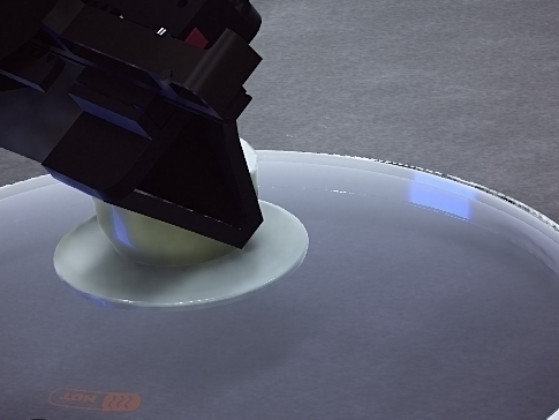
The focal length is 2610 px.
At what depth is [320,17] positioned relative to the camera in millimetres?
1022

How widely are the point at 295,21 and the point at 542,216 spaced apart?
264 millimetres

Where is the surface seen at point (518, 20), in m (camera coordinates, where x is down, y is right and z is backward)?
(-0.073, 0.092, -1.009)

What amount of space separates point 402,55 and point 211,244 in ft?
0.96

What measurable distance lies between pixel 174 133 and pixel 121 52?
2.5cm

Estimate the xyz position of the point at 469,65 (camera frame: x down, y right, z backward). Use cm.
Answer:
(-5.3, 7.0, -96.7)

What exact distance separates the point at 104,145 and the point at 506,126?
30.2cm

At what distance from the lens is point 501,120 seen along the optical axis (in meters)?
0.92

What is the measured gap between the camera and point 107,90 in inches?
24.96

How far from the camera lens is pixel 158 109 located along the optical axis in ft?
2.05

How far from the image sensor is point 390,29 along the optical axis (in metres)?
1.01

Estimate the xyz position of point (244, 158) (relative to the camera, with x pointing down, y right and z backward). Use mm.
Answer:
(-13, -9, -684)

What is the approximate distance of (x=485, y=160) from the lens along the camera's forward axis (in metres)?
0.88

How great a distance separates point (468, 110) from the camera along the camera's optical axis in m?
0.93

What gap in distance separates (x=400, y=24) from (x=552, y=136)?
0.13 metres

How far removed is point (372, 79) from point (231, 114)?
35.6 cm

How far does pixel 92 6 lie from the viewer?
2.129 ft

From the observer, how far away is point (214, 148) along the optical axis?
0.68m

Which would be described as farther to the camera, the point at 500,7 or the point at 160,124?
the point at 500,7
